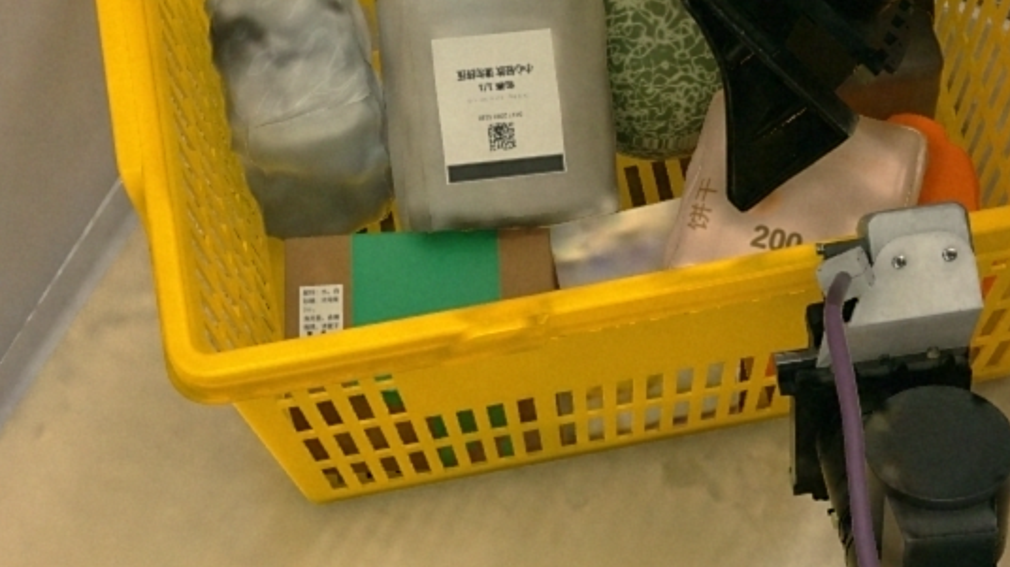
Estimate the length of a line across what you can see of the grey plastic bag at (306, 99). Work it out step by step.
Physical span: about 8.3 cm
Edge pixels: (226, 117), (380, 83)
Span in the image = sqrt((380 - 226)^2 + (117 - 83)^2) = 158 px
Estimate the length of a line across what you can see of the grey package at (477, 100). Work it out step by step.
Physical span: about 11.2 cm
Edge pixels: (386, 109), (610, 88)
Span in the image = sqrt((610 - 386)^2 + (109 - 88)^2) = 225 px
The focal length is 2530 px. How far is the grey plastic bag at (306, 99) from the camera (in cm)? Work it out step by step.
Depth = focal length * physical span / span in the image = 2530 * 8.3 / 158 = 132.9 cm
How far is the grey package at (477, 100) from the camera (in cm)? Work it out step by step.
Depth = focal length * physical span / span in the image = 2530 * 11.2 / 225 = 125.9 cm
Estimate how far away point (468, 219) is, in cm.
122.3
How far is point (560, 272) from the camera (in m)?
1.251
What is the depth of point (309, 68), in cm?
125.4
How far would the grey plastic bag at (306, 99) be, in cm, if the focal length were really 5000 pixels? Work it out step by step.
Depth = focal length * physical span / span in the image = 5000 * 8.3 / 158 = 262.7 cm
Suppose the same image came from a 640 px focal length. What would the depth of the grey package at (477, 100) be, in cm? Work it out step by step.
Depth = focal length * physical span / span in the image = 640 * 11.2 / 225 = 31.9 cm
